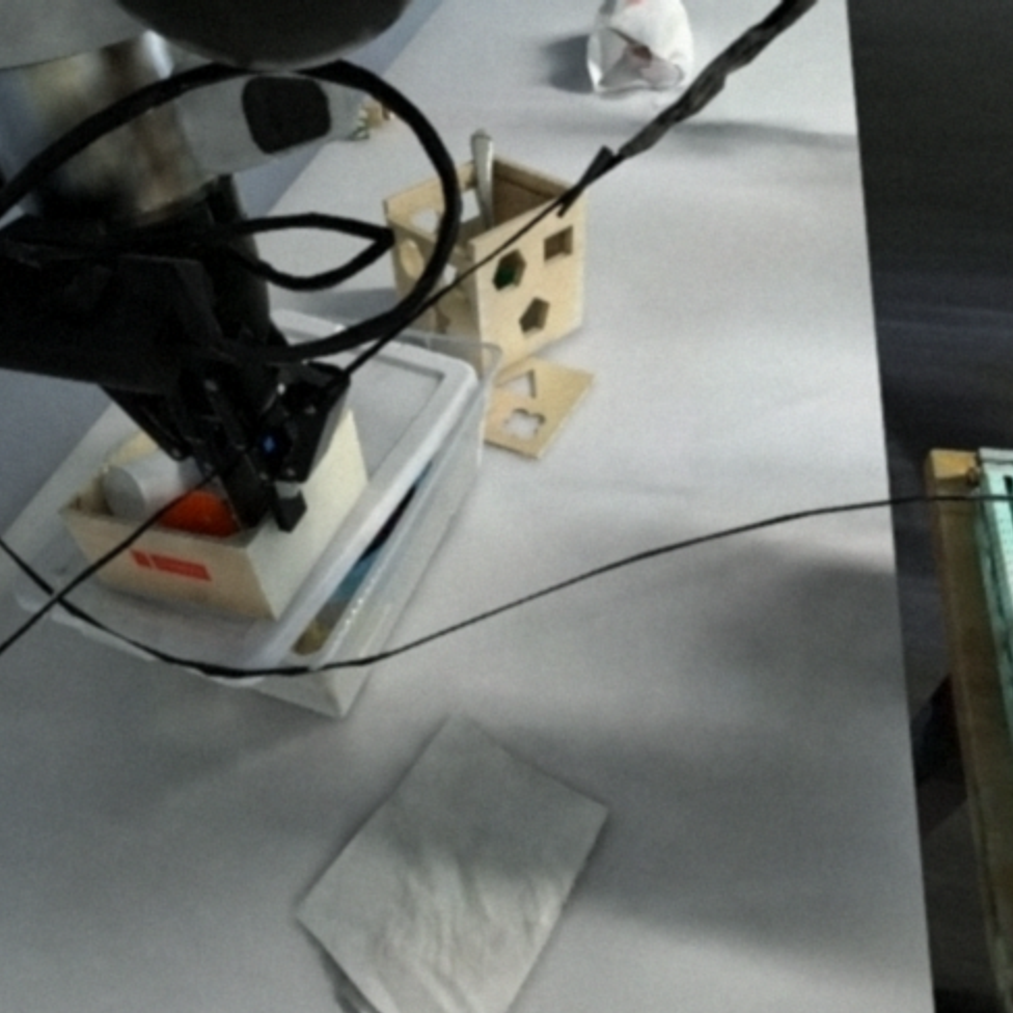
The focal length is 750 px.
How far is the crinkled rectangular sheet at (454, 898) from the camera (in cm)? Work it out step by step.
Physical span ≈ 13.4 cm
Endpoints: (355, 837), (540, 952)
Span in the image = sqrt((540 - 355)^2 + (952 - 837)^2) = 218 px
Depth = focal length * physical span / span in the image = 750 * 13.4 / 218 = 46.1 cm
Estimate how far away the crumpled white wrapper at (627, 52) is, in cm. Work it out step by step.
Physical span ≈ 16.1 cm
Endpoints: (587, 52), (692, 52)
Span in the image = 692 - 587 = 105 px
Depth = focal length * physical span / span in the image = 750 * 16.1 / 105 = 115.0 cm
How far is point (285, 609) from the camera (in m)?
0.454
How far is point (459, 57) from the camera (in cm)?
134.5
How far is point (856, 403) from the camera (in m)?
0.703
